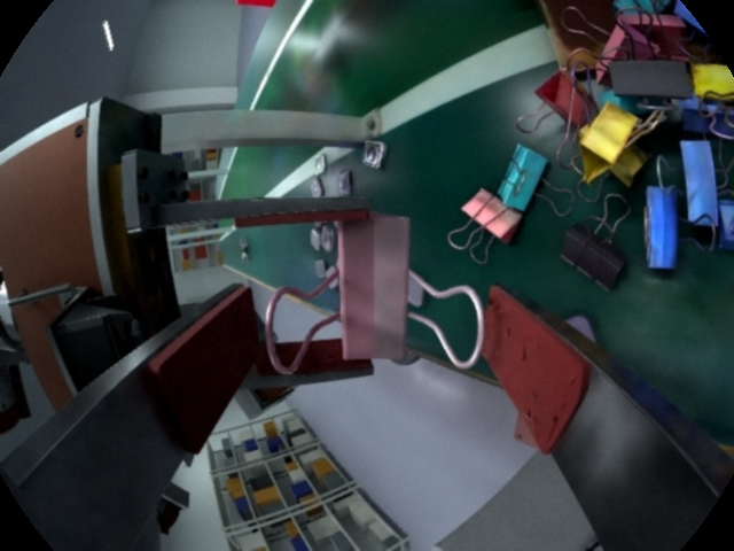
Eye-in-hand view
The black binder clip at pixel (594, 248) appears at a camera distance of 16 cm.
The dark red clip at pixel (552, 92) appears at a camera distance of 15 cm.
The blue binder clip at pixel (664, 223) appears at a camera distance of 11 cm.
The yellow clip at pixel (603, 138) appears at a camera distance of 11 cm.
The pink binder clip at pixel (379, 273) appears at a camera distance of 10 cm.
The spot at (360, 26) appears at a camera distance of 37 cm.
